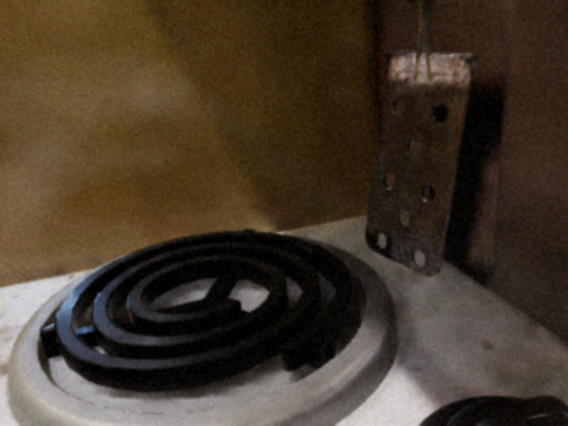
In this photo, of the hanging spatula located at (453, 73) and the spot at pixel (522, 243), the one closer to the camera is the hanging spatula located at (453, 73).
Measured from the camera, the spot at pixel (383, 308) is 19.5 centimetres away.
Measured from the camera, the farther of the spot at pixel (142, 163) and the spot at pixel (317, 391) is the spot at pixel (142, 163).
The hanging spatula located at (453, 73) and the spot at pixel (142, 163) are 17.2 centimetres apart.
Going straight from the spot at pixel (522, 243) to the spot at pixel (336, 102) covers 12.1 centimetres.
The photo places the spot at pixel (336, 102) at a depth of 28.2 centimetres.
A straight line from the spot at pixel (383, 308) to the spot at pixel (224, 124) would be 12.1 centimetres long.
